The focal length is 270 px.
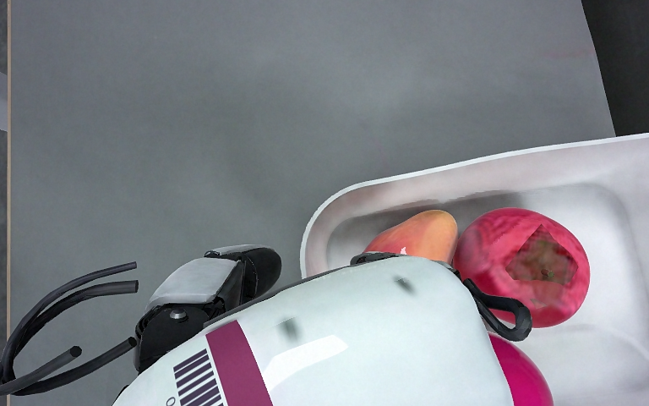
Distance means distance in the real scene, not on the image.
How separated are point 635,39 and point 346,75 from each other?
449mm

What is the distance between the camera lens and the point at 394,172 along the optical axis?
26.0cm

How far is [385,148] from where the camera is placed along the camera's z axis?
263mm

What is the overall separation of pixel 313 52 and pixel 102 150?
0.239m

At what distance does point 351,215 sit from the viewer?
0.788 feet

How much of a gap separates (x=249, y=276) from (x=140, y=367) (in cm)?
8.3

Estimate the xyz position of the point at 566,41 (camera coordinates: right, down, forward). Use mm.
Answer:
(232, -155, 262)

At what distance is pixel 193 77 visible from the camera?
0.931 ft

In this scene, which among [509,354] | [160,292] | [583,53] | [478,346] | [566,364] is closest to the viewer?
[478,346]

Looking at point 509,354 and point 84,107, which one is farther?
point 84,107

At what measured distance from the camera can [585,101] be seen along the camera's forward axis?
25.5 cm

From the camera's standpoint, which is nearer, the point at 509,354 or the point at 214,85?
the point at 509,354

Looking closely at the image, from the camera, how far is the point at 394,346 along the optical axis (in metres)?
0.057

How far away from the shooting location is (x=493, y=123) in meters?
0.259

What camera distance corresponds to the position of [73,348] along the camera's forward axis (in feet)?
0.169

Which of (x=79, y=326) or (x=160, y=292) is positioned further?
(x=79, y=326)

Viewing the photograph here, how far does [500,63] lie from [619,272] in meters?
0.214

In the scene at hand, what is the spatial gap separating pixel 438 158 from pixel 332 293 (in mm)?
231

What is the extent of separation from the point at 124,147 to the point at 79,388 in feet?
0.773

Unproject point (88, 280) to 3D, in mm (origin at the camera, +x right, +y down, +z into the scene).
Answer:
(-61, 20, 71)

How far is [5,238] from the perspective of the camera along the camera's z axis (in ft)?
3.688

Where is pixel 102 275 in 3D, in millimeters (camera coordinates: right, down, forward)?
(-59, 19, 72)

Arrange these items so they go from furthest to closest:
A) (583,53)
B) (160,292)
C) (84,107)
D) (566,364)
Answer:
1. (84,107)
2. (583,53)
3. (566,364)
4. (160,292)
